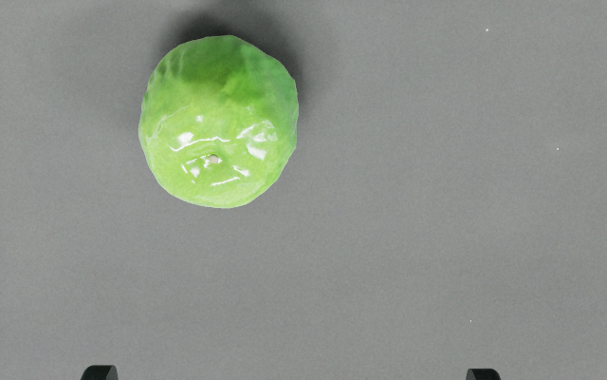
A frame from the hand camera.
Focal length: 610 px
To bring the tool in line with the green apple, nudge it left.
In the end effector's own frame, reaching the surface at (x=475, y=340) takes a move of 127 mm to the right, 166 mm down and 222 mm forward.
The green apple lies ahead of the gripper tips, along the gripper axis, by 113 mm.
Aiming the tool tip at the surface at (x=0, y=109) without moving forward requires 159 mm to the left and 14 mm up.
